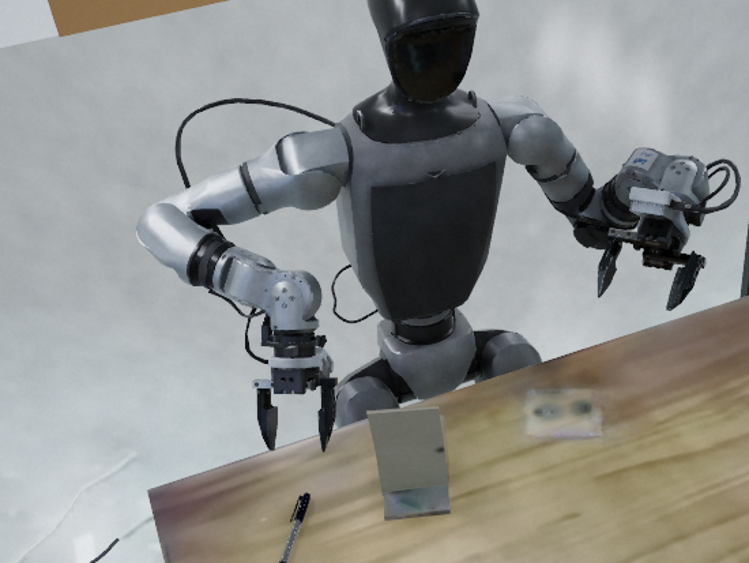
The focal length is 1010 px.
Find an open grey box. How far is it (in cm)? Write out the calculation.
Position in the image: (420, 451)
Edges: (377, 465), (449, 459)
Apparent span = sqrt((449 - 377)**2 + (465 - 459)**2) = 72 px
Real span ~ 8.6 cm
Depth = focal length * real span / apparent span = 1010 * 8.6 / 72 = 120.6 cm
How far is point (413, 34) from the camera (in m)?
1.107
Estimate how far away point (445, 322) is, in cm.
146.7
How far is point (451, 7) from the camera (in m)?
1.085
